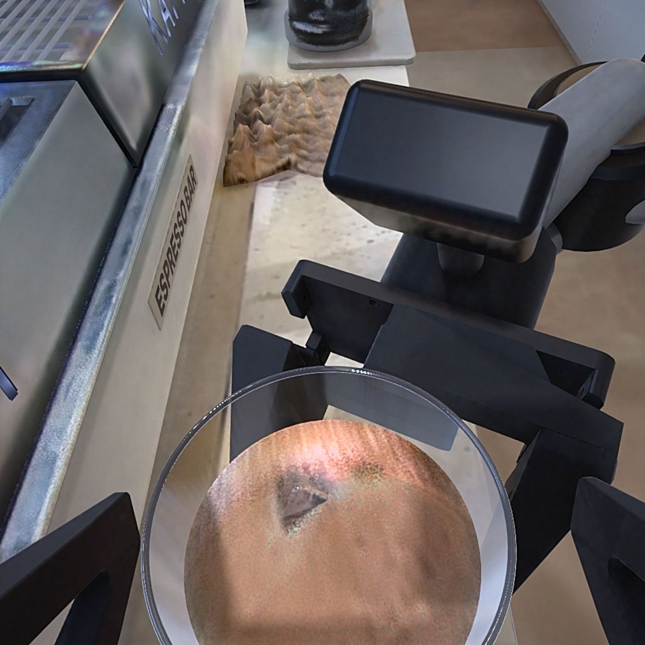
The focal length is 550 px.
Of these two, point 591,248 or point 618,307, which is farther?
point 618,307

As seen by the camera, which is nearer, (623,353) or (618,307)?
(623,353)

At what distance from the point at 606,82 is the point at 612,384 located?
1.31 metres

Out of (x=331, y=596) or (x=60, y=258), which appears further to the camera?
(x=60, y=258)

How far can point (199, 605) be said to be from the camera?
0.407ft

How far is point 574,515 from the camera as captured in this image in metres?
0.11

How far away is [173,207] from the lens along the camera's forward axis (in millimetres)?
296

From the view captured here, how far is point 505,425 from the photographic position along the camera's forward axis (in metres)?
0.15

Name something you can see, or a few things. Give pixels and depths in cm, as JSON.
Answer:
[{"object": "brown rag", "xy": [260, 147], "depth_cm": 45.7}]

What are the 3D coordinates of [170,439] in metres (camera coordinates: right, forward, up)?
(-0.086, 0.309, -0.066)

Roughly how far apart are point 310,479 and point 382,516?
0.81 inches

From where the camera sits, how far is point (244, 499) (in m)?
0.14

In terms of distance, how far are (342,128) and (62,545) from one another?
0.283 ft

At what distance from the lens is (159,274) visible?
0.27 meters

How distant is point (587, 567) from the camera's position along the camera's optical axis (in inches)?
4.09

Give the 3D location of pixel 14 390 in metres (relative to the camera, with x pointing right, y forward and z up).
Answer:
(-0.098, 0.174, -0.022)

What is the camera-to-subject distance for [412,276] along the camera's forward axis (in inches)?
7.09

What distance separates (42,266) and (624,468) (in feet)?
4.22
